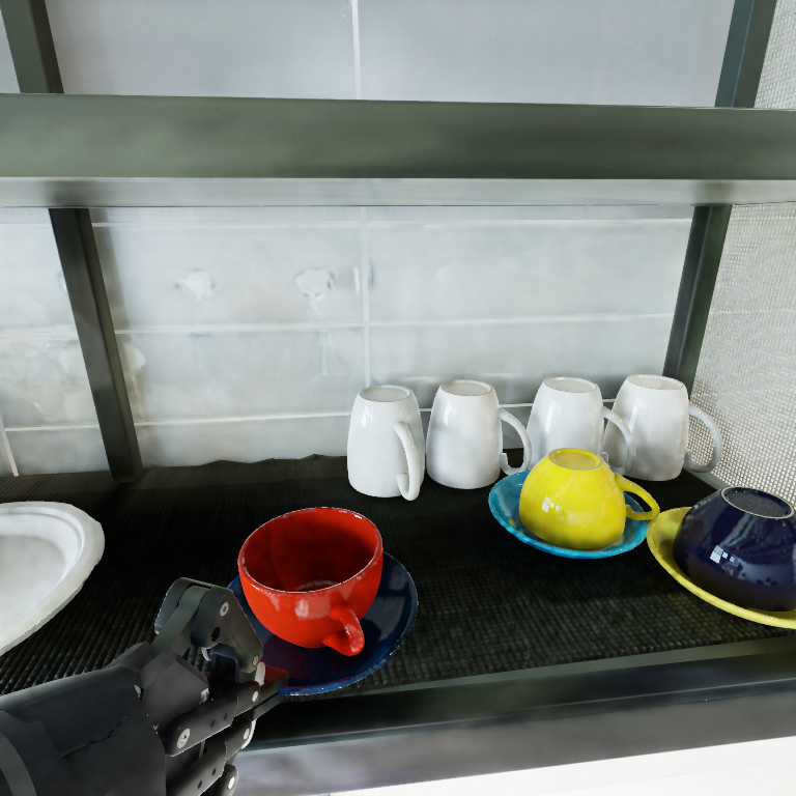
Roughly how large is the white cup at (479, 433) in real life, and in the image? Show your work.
Physical span ≈ 11.6 cm
Edge pixels: (479, 381), (479, 488)
Span in pixels = 488 - 381 = 107 px
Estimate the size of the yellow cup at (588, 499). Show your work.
Physical span ≈ 7.9 cm
Edge pixels: (556, 544), (611, 470)
Span in pixels = √((611 - 556)² + (544 - 470)²) = 92 px
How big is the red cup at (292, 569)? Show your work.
Physical span ≈ 8.9 cm
Edge pixels: (238, 556), (377, 591)
Span in pixels = √((377 - 238)² + (591 - 556)²) = 143 px
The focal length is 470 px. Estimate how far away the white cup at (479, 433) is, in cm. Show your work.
Depth = focal length × physical span / span in pixels = 470 × 11.6 / 107 = 51.0 cm
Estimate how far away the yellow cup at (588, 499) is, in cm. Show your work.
Depth = focal length × physical span / span in pixels = 470 × 7.9 / 92 = 40.4 cm
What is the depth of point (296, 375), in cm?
53.7
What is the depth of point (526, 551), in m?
0.412
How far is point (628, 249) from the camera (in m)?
0.529
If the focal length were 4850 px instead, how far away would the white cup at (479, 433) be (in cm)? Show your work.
Depth = focal length × physical span / span in pixels = 4850 × 11.6 / 107 = 525.8 cm
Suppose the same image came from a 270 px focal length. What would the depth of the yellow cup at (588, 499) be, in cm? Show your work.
Depth = focal length × physical span / span in pixels = 270 × 7.9 / 92 = 23.2 cm
